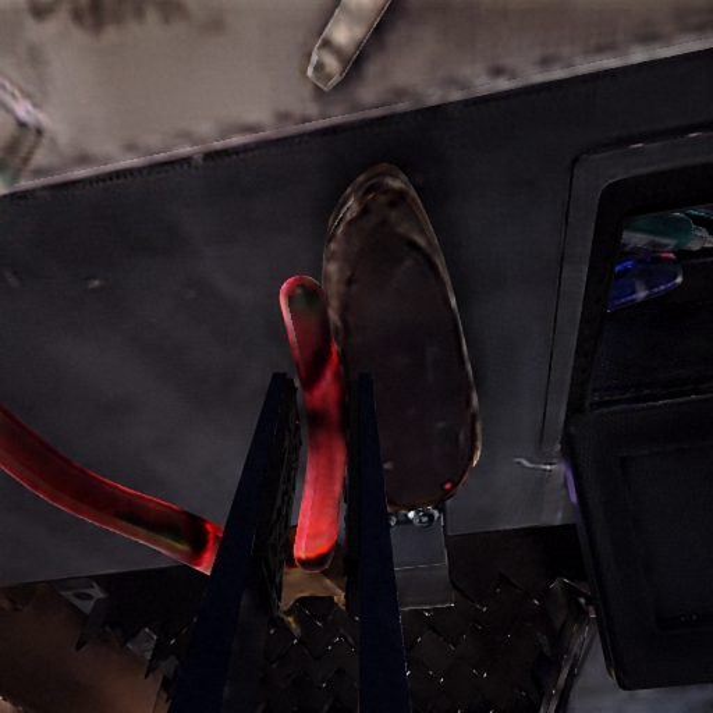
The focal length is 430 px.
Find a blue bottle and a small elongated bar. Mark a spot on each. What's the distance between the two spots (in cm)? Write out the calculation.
Blue bottle: at (641, 276), depth ~ 25.0 cm
Small elongated bar: at (350, 36), depth ~ 10.2 cm
Offset in the image plane ~ 16.9 cm
Depth offset = 25.0 - 10.2 = 14.8 cm
Total distance = sqrt(offset in the image plane**2 + depth offset**2) = sqrt(16.9**2 + 14.8**2) = 22.5 cm
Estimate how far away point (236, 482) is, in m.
0.249
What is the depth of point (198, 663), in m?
0.064
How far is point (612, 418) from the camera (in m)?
0.223
